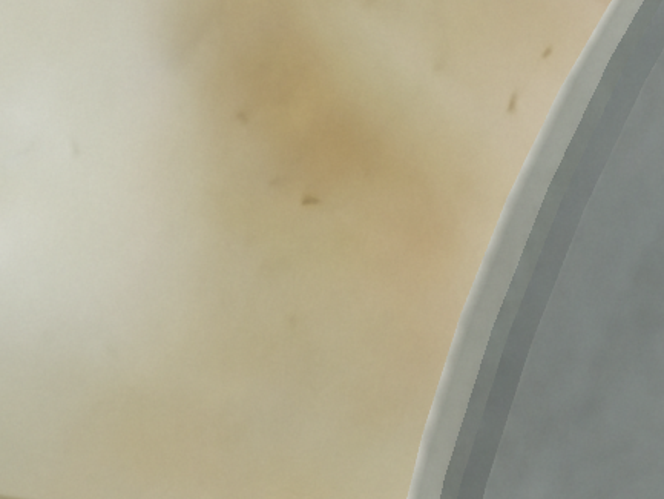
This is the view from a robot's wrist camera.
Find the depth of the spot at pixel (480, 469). approx. 85 mm
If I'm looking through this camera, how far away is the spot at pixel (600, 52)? approx. 90 mm
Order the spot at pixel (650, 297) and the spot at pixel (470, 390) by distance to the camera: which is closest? the spot at pixel (470, 390)
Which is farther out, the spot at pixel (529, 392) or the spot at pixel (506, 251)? the spot at pixel (529, 392)
